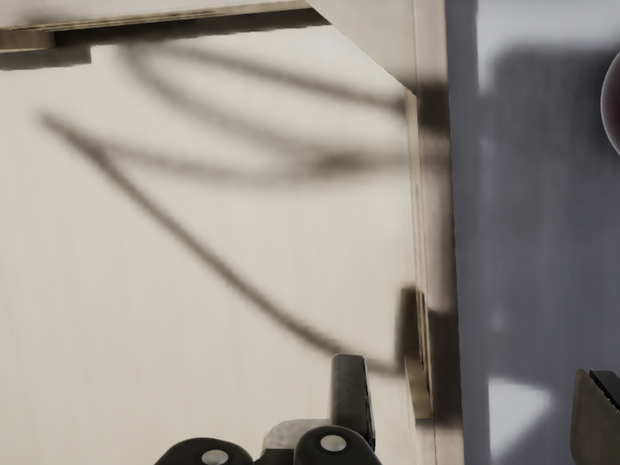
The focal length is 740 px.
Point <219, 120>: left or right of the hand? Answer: From what I can see, left.
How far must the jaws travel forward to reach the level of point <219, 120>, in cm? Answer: Close to 9.9 centimetres.
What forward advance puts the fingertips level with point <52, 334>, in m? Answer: Still 0.102 metres.
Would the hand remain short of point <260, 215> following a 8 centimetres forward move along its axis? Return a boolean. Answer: true
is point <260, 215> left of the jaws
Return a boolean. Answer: true
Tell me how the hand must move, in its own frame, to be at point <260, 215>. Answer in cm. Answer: Move the gripper 5.4 centimetres to the left, 2.0 centimetres up and 9.9 centimetres forward.
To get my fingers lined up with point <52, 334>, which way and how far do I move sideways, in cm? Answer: For point <52, 334>: 13.3 centimetres to the left.
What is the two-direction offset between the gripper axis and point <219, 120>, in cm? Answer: In the gripper's frame, pointing the fingers straight at point <219, 120> calls for a shift of 6.8 centimetres to the left and 5.3 centimetres up.
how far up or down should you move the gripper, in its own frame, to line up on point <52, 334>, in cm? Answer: The up/down offset of point <52, 334> from the tool axis, in the tool frame, is 2.6 centimetres down.
